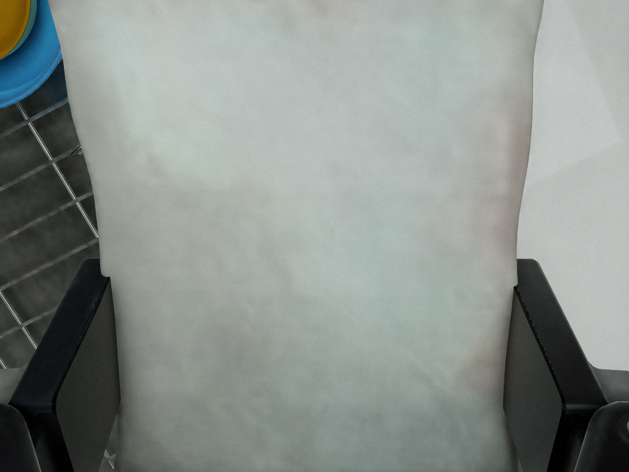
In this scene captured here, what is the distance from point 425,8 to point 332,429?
0.236ft

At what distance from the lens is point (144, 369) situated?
0.120m

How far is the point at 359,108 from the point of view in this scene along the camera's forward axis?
107mm

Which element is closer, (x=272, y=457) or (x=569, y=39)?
(x=272, y=457)

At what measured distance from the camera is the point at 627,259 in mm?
202

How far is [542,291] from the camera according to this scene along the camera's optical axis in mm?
112

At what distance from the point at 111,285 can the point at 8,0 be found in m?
0.334

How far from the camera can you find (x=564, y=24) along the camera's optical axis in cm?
18.5

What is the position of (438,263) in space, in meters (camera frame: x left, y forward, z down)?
(-0.020, 0.113, 0.005)

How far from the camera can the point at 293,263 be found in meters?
0.113

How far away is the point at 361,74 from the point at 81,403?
0.212 ft

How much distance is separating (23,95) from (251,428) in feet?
0.999

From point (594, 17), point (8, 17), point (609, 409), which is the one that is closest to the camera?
point (609, 409)

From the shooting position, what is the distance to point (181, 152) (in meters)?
0.109

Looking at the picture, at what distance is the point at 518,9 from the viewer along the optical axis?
105 mm

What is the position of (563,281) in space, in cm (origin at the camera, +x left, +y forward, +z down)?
(-7.4, 20.3, 1.3)

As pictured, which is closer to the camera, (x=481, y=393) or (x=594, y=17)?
(x=481, y=393)

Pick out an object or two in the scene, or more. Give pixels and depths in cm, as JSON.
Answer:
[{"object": "sink grid rack", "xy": [32, 341], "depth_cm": 44.9}]
